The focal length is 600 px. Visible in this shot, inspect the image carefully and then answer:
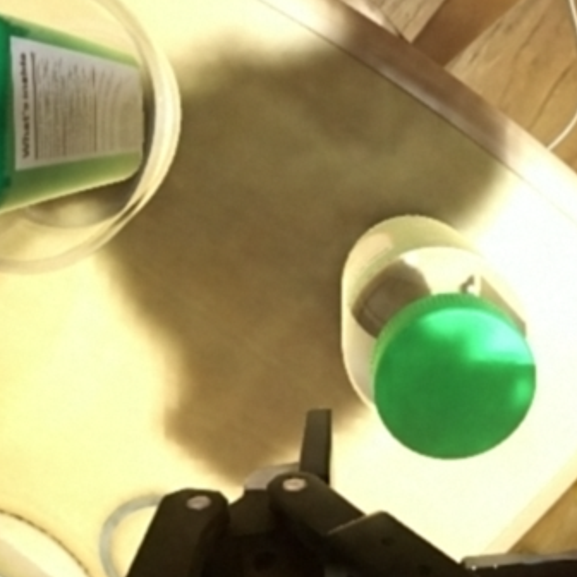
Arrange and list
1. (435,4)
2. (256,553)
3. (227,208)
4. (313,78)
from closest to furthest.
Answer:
(256,553)
(313,78)
(227,208)
(435,4)

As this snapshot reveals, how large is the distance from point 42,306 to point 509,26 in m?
0.981

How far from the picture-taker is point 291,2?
1.041ft

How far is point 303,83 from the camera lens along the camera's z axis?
1.078ft

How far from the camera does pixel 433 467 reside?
381 millimetres

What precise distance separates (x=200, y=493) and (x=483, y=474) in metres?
0.320

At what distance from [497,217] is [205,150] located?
17.3 cm

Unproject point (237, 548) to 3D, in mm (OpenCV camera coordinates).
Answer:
(-10, 49, 106)

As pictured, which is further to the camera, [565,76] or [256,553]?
[565,76]

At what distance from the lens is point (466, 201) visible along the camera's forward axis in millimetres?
337

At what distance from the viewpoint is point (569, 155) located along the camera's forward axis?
1052 millimetres

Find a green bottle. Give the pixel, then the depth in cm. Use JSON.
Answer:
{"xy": [72, 117], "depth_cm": 23.7}

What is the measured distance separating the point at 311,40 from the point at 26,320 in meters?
0.251

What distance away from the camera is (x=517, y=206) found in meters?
0.334

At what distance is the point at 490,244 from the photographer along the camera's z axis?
34.2 centimetres

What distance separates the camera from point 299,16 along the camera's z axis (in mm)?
319

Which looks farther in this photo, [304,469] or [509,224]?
[509,224]

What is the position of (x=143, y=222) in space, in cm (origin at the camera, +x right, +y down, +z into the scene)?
(-8.7, -4.1, 35.7)
